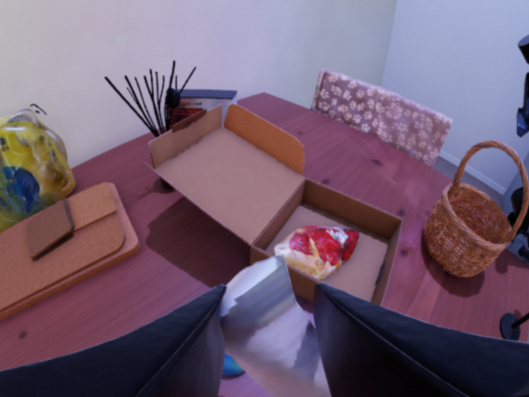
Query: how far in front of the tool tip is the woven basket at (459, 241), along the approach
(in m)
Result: 0.236
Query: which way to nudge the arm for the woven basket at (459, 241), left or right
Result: right
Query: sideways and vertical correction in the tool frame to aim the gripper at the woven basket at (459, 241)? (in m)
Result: right 0.334; down 0.082
